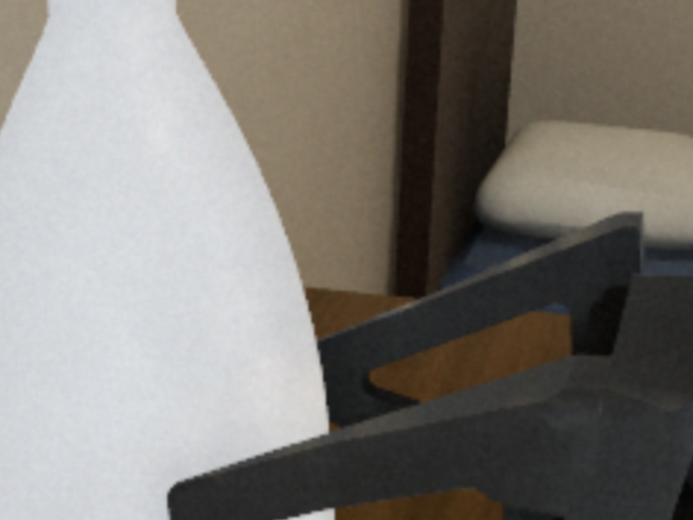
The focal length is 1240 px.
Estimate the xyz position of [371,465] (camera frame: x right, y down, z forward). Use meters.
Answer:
(0.004, 0.031, 0.186)

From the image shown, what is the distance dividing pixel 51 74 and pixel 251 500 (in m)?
0.09

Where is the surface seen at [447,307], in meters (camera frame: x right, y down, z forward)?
(0.021, 0.010, 0.259)

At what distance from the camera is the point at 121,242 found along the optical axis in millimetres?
216

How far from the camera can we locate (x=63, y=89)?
227 millimetres

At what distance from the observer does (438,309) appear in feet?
0.85

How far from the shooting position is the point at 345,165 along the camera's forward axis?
4.677 feet

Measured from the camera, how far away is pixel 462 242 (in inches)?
81.31

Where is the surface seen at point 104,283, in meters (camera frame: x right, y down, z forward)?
(-0.042, 0.004, 0.214)

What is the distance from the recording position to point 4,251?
0.22m

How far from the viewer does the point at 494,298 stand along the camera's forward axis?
25.7 cm

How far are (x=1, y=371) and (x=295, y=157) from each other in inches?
39.36

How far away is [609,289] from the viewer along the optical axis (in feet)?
0.82

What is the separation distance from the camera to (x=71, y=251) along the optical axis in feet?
0.71

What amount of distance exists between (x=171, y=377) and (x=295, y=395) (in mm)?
27
